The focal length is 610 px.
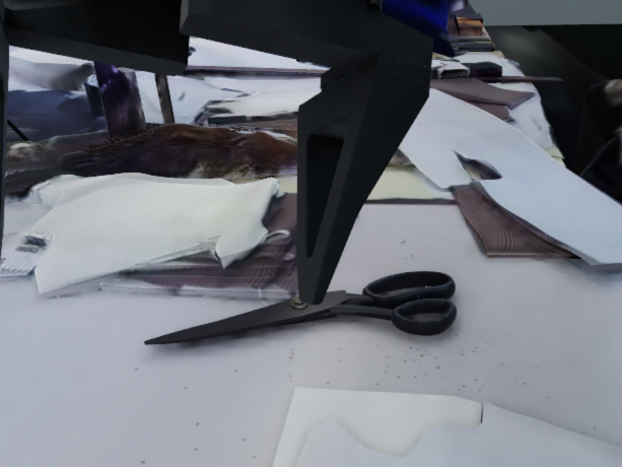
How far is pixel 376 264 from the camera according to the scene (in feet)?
2.094

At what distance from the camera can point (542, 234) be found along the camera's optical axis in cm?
64.2

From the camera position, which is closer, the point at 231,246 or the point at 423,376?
the point at 423,376

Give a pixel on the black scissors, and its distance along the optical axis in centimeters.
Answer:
(270,317), 54.1 centimeters

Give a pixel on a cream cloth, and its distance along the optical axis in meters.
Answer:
(157,212), 0.681 meters

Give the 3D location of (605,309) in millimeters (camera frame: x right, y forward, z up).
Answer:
(272, 536, -70)

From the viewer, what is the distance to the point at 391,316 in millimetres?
532

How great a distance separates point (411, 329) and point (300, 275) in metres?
0.327

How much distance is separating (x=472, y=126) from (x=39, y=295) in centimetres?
66.7

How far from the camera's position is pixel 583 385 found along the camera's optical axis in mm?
449

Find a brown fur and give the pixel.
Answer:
(258, 155)

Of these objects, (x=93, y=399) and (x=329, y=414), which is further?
(x=93, y=399)

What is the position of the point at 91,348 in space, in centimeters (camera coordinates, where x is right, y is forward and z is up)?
(-19.0, 54.3, -10.1)

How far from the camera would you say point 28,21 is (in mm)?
189

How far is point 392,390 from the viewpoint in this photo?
1.518 feet

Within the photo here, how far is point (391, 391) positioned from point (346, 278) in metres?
0.175

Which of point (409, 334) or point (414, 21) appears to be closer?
point (409, 334)

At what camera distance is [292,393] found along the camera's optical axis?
0.469 metres

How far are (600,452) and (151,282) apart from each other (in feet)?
1.429

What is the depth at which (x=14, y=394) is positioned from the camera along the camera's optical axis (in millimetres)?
496
